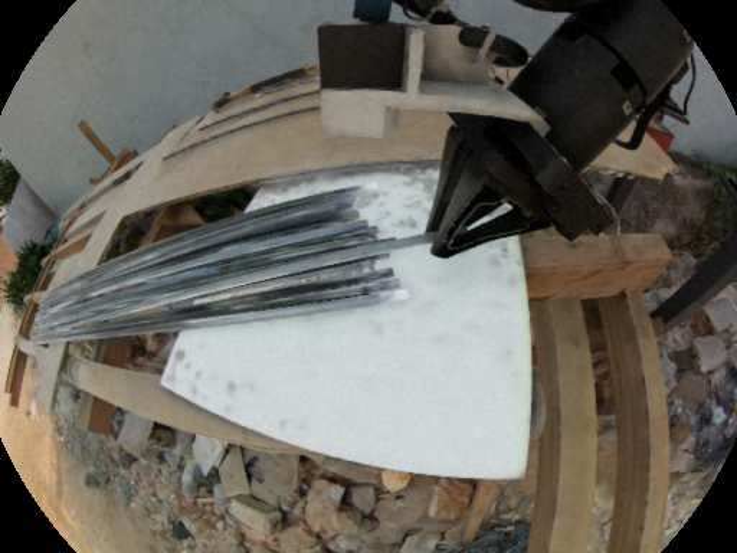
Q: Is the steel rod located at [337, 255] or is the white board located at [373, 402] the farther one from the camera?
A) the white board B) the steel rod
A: B
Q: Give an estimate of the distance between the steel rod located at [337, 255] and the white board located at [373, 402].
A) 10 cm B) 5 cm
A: A
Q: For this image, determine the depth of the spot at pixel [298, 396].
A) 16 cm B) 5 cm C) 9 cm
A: A
